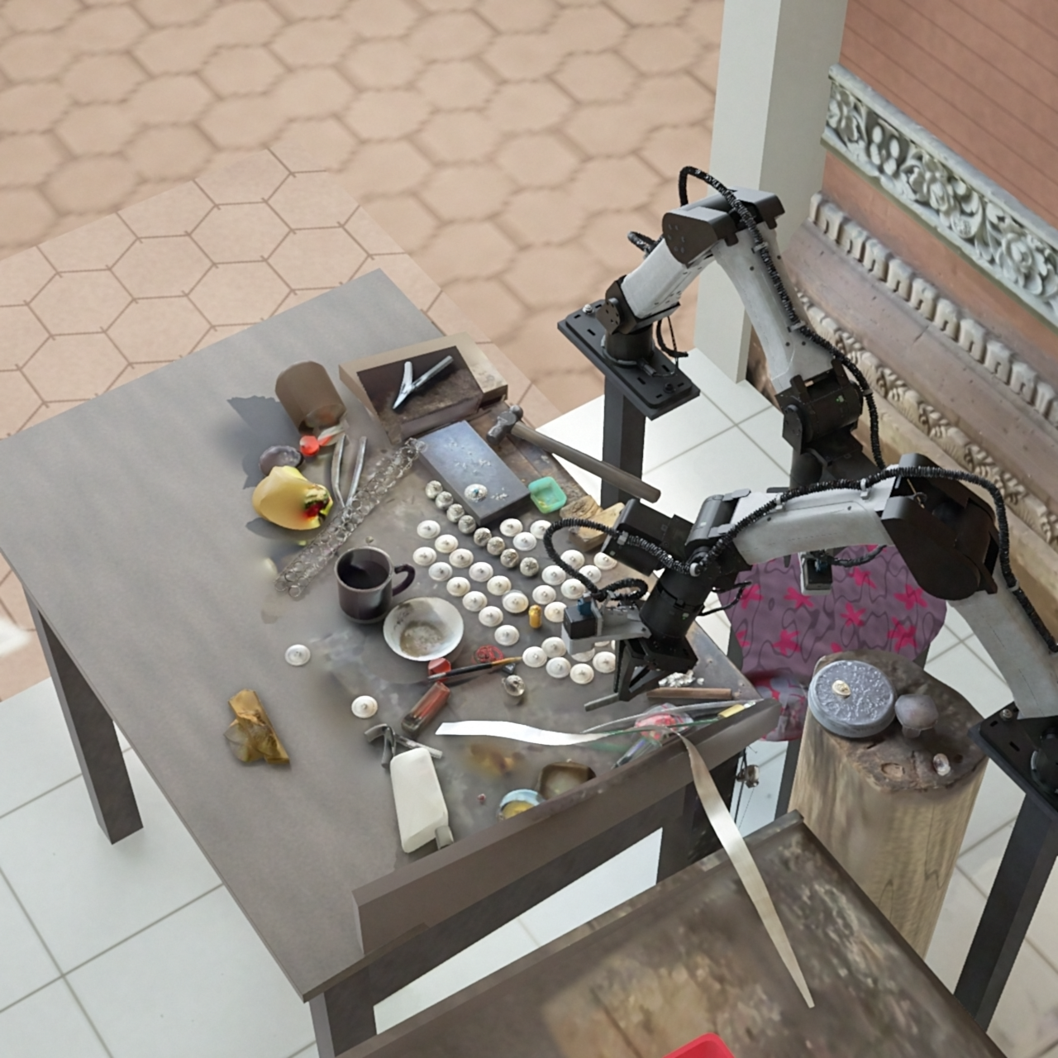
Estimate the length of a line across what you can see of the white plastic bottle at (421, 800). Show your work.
True span ≈ 5.2 cm
Edges: (396, 806), (442, 796)
Span in the image = √((442 - 396)² + (806 - 796)²) = 47 px
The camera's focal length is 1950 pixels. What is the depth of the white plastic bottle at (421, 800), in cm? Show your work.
Depth = focal length × true span / span in the image = 1950 × 5.2 / 47 = 215.7 cm
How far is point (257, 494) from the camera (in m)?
2.433
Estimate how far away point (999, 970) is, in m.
2.458
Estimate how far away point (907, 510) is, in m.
1.883
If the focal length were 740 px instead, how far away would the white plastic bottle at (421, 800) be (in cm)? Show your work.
Depth = focal length × true span / span in the image = 740 × 5.2 / 47 = 81.9 cm
